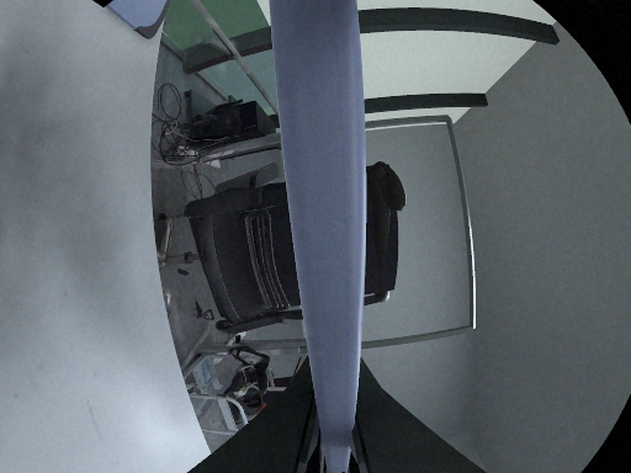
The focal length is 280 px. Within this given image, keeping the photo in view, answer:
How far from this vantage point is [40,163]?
13.7cm

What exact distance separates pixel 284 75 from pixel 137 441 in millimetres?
328

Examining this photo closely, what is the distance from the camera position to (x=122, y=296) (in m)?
0.225

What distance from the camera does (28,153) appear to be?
125mm

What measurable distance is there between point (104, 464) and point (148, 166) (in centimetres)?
32.6

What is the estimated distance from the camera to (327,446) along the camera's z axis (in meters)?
0.048

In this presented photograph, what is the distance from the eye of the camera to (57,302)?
147 mm

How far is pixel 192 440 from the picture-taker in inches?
10.50

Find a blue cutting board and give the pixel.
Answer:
(328, 260)

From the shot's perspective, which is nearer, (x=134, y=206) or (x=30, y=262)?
(x=30, y=262)

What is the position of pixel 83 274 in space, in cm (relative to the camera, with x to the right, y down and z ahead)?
(-20.3, 3.3, 18.0)

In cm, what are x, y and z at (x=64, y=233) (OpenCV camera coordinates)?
(-21.0, -0.3, 16.4)

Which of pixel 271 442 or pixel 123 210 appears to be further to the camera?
pixel 123 210

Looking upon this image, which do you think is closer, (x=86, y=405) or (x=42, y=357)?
(x=42, y=357)

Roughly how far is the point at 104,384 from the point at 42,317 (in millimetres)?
86

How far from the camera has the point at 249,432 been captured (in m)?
0.043

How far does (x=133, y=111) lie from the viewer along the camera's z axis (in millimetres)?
252
